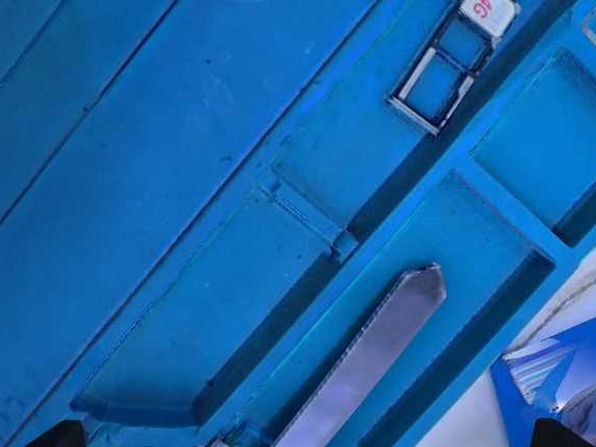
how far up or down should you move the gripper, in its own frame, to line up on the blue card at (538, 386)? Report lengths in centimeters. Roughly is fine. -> down 4 centimeters
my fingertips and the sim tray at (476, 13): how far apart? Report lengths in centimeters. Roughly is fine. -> 11 centimeters
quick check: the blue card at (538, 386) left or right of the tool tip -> right
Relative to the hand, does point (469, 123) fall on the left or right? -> right
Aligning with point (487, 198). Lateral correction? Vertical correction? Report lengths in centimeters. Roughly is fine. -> right 5 centimeters and up 2 centimeters
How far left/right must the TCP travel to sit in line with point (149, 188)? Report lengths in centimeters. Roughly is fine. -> left 4 centimeters
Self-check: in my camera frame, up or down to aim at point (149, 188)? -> up
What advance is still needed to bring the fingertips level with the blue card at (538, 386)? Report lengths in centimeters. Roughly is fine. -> 7 centimeters
